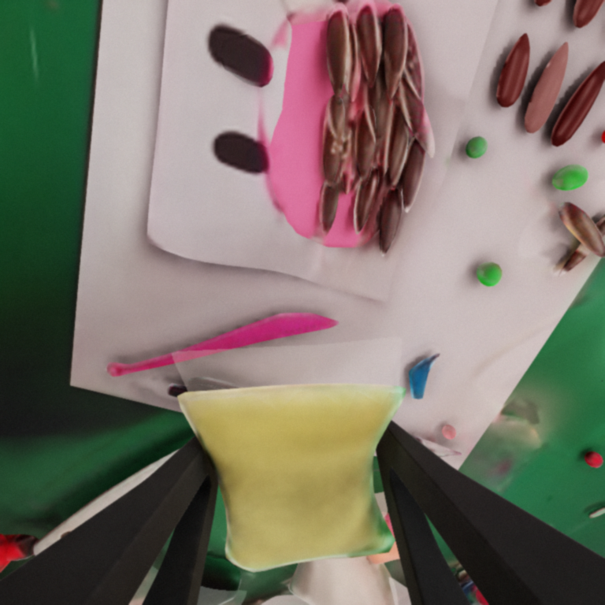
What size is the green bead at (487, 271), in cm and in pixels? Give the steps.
Physical size ≈ 1.0 cm
Endpoints: (480, 264), (498, 282)
Size in the image = √((498 − 480)² + (282 − 264)²) = 25 px
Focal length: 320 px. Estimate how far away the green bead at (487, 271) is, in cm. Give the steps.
Distance from the camera = focal length × physical size / size in the image = 320 × 1.0 / 25 = 12.8 cm
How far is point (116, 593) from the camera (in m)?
0.047
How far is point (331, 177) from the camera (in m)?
0.114
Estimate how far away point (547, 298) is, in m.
0.147
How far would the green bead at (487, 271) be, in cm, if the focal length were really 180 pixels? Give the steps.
Distance from the camera = focal length × physical size / size in the image = 180 × 1.0 / 25 = 7.2 cm
